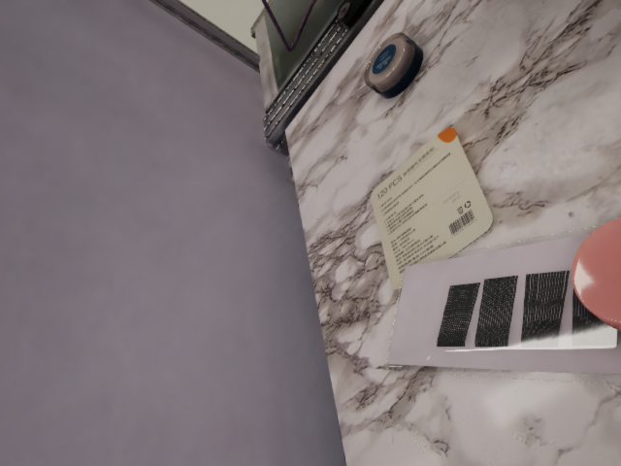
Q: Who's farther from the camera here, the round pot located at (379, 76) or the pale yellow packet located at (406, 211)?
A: the round pot
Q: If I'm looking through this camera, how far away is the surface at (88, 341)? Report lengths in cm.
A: 33.5 cm
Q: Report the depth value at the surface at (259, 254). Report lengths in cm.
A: 53.2 cm
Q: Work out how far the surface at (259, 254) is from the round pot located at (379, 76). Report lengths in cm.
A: 23.1 cm
